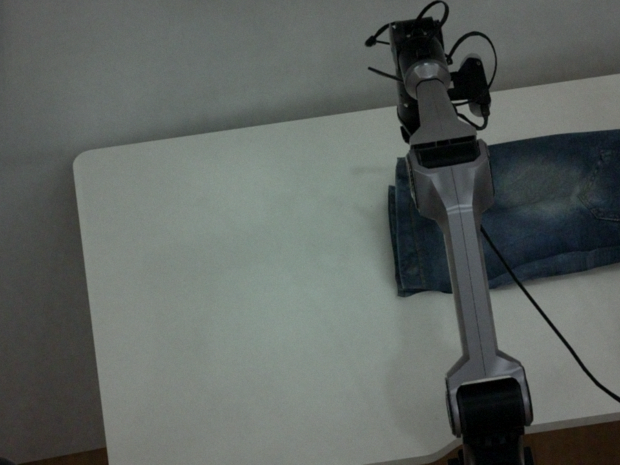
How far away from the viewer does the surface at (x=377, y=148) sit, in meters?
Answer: It's roughly 4.42 meters from the lens.
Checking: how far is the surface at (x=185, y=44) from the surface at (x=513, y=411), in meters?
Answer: I'd say 0.85 meters.
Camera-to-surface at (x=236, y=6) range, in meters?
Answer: 4.33 meters from the camera.
